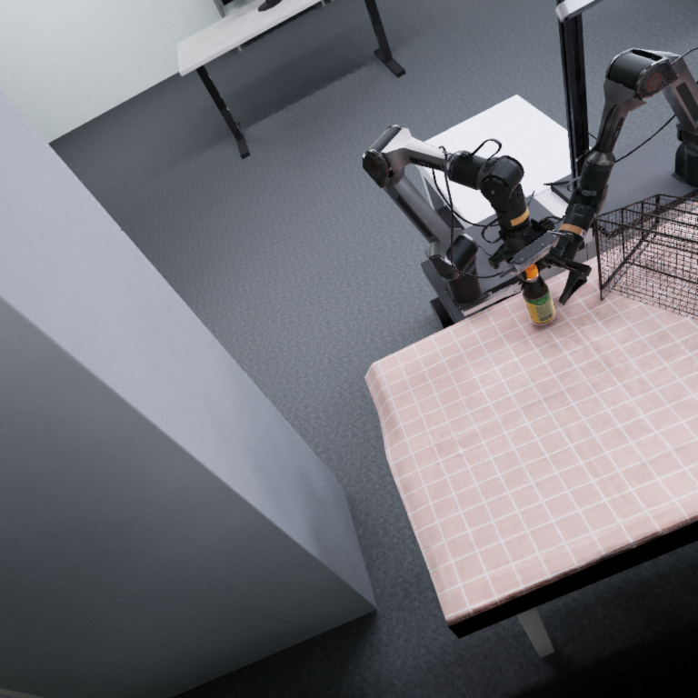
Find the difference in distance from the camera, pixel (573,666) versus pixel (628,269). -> 25.9 cm
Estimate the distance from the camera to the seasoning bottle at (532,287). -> 112.5 cm
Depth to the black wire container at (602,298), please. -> 118.0 cm
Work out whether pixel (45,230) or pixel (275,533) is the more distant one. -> pixel (275,533)
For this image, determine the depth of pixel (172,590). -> 128.3 cm
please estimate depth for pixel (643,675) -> 135.9 cm
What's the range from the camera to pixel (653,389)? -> 102.2 cm
